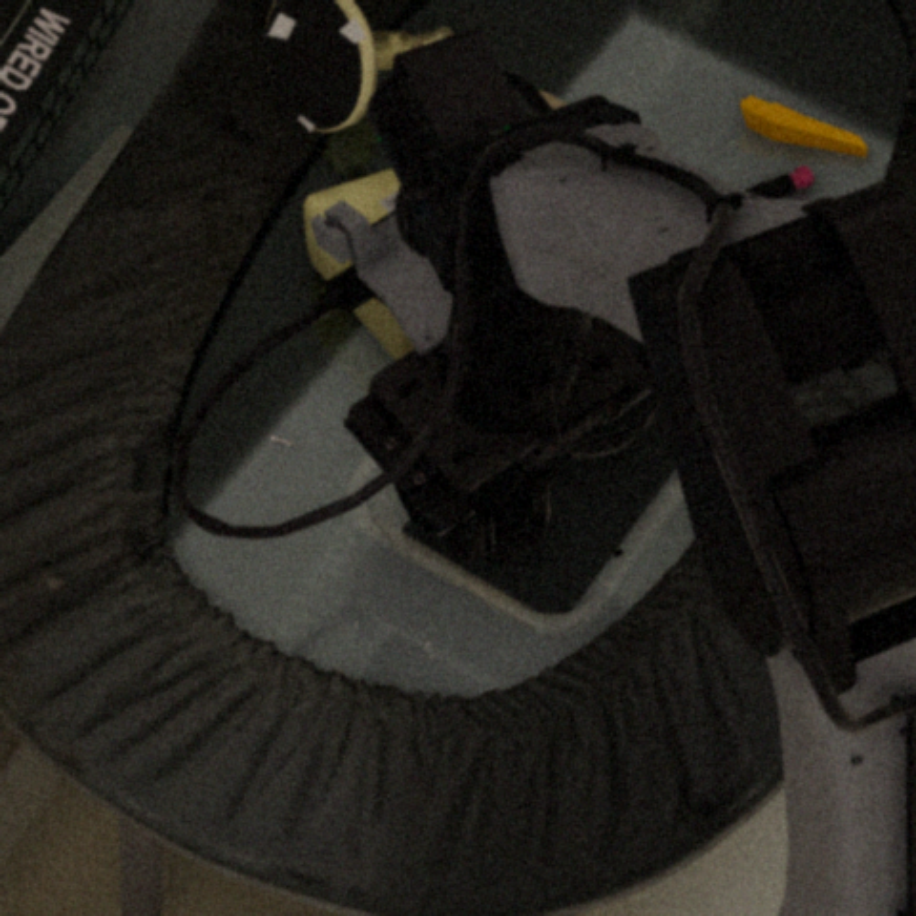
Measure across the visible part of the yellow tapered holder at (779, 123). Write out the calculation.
Physical size ≈ 6.6 cm
Opposite edges: (740, 108), (862, 156)
Size in the image = √((862 - 740)² + (156 - 108)²) = 131 px
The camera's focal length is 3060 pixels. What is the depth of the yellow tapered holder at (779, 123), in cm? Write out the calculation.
Depth = focal length · physical size / size in the image = 3060 · 6.6 / 131 = 154.2 cm
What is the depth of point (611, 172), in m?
1.069
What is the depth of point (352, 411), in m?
1.309
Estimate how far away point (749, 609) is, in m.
0.959
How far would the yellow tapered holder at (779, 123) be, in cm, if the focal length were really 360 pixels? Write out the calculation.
Depth = focal length · physical size / size in the image = 360 · 6.6 / 131 = 18.1 cm
